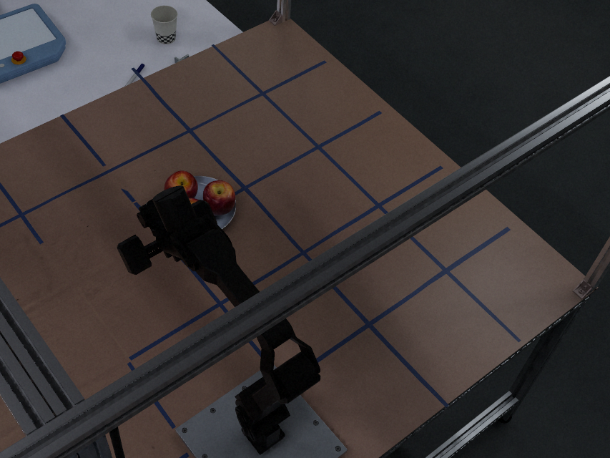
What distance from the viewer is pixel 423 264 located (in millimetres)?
1971

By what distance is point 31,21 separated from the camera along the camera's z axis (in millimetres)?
2472

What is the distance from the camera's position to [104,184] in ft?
6.721

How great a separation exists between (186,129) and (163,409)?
0.784 meters

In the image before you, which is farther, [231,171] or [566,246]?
[566,246]

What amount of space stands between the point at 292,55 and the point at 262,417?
1172 millimetres

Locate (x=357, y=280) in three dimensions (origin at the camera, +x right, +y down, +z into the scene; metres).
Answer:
(0.123, 0.120, 1.931)

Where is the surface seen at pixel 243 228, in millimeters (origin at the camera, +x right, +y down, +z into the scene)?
(-148, -1, 1998)

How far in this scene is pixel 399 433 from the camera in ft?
5.623

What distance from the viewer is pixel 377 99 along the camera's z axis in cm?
229.1

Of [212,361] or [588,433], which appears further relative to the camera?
[588,433]

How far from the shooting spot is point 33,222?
1968 millimetres

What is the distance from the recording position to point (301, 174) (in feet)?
6.923

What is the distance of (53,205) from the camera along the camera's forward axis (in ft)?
6.563

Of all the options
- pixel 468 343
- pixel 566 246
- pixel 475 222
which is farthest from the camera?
pixel 566 246

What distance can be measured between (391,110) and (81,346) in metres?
1.038

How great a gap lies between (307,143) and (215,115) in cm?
25.9
